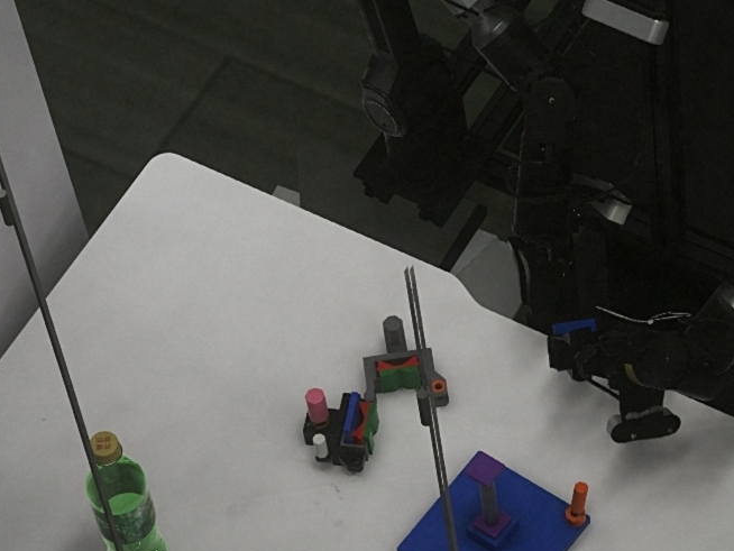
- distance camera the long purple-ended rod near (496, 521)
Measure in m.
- 3.57 m or so.
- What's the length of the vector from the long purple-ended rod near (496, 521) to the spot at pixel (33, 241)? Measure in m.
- I get 0.66 m.
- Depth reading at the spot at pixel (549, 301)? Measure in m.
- 3.59 m or so.
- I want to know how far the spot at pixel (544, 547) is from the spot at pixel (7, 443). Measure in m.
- Around 0.61 m.
